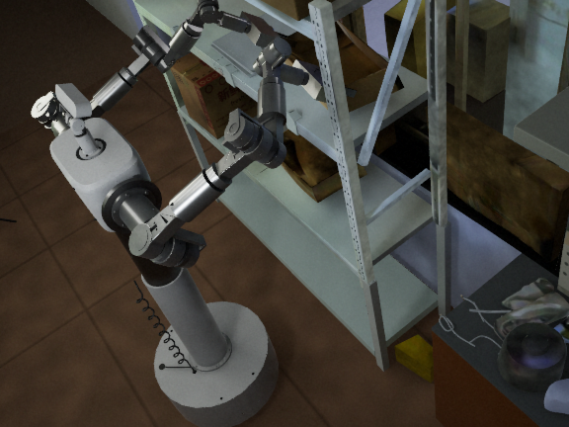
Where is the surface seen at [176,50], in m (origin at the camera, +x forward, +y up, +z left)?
(2.012, 0.534, 0.355)

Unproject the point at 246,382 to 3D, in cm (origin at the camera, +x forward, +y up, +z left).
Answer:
(251.5, -69.5, 15.7)

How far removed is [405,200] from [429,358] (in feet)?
2.269

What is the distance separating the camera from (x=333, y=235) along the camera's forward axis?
7.733 ft

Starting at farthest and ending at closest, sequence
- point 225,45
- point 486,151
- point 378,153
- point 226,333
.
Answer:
point 226,333, point 378,153, point 225,45, point 486,151

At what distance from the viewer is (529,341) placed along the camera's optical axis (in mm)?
1739

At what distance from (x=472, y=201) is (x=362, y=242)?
0.481m

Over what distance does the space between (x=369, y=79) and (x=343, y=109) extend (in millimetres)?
236

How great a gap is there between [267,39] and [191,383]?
1.456m

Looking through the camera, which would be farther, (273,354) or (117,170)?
(273,354)

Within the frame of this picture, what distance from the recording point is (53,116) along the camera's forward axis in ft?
6.673

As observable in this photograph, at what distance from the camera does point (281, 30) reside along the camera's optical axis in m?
2.262

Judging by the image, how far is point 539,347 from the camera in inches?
67.69

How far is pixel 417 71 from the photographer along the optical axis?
2322 mm

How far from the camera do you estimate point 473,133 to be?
201.0 centimetres

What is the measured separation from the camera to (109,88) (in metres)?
2.094

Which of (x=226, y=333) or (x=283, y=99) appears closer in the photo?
(x=283, y=99)

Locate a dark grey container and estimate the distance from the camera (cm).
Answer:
[520,357], 173.3 cm
